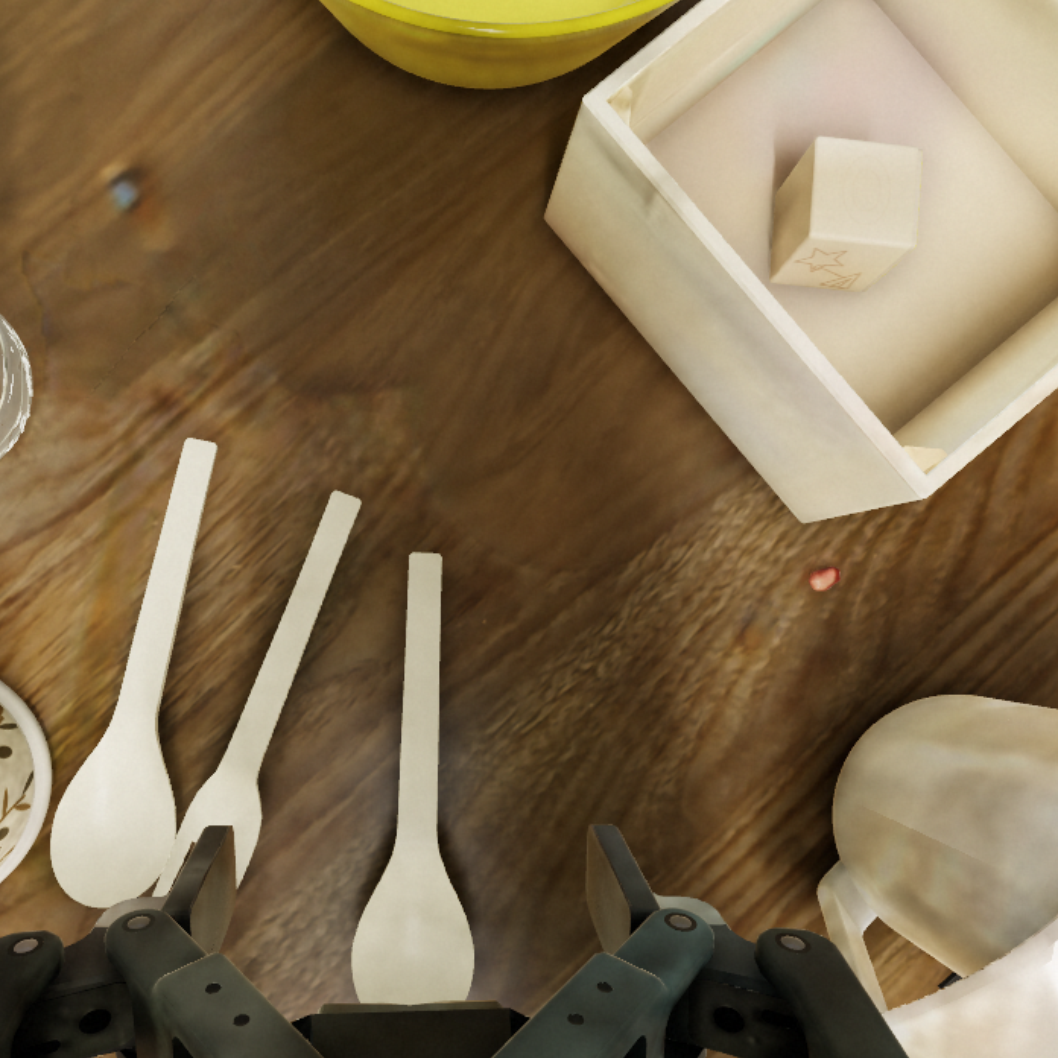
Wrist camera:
the fork at (x=222, y=795) → the spoon at (x=129, y=807) length (centimeters): 3.0
width of the wooden block cube at (x=835, y=221) in scene (centimeters): 4.2
